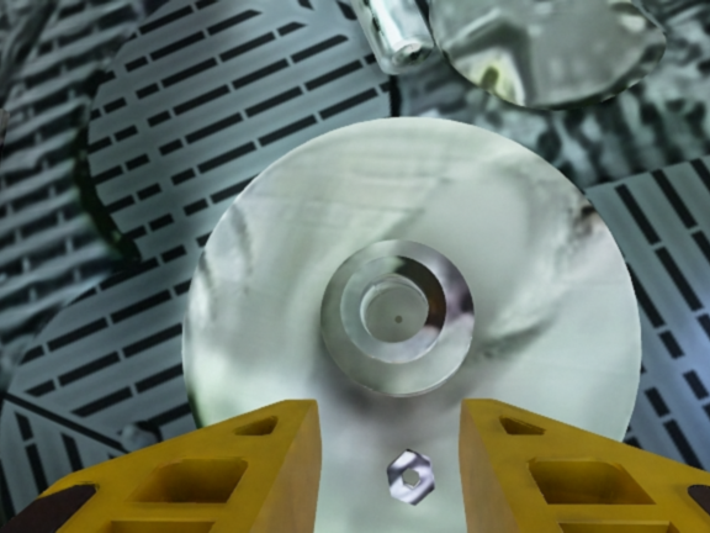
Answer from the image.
> Looking at this photo, what's the depth of the steel bushing located at (x=387, y=32)? (in centimeters) Return JSON.
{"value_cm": 23}
> Looking at this photo, what's the depth of the point at (x=520, y=226)? (in centimeters) Return JSON.
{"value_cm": 17}
> Looking at this photo, what's the depth of the point at (x=324, y=162)? (in centimeters) Return JSON.
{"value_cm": 18}
> Looking at this photo, what's the depth of the small nut located at (x=396, y=475)? (in centimeters) Return JSON.
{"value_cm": 15}
> Looking at this photo, what's the depth of the point at (x=489, y=341)? (in centimeters) Return JSON.
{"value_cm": 16}
> Looking at this photo, what's the depth of the point at (x=273, y=481)? (in centimeters) Return JSON.
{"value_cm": 7}
> Report the depth value at the point at (x=604, y=85). (in centimeters) Return JSON.
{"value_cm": 22}
